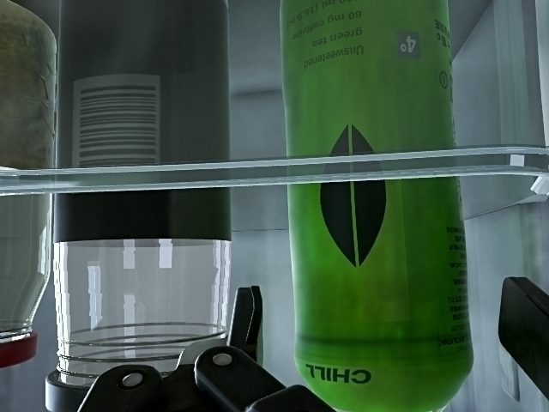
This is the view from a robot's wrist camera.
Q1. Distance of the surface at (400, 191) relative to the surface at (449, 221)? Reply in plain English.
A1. Best guess: 0.8 inches.

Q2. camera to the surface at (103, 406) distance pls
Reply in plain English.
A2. The camera is 3.9 inches from the surface at (103, 406).

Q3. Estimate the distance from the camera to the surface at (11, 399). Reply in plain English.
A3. Its depth is about 14.7 inches.

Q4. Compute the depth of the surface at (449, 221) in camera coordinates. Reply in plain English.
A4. Close to 6.7 inches.

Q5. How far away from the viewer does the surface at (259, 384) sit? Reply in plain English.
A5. The surface at (259, 384) sits about 4.0 inches away.

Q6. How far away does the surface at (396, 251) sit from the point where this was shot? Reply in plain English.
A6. It's about 6.4 inches away.

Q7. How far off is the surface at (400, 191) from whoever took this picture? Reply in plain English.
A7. The camera is 6.5 inches from the surface at (400, 191).

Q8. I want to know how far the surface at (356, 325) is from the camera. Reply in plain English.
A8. Close to 6.4 inches.

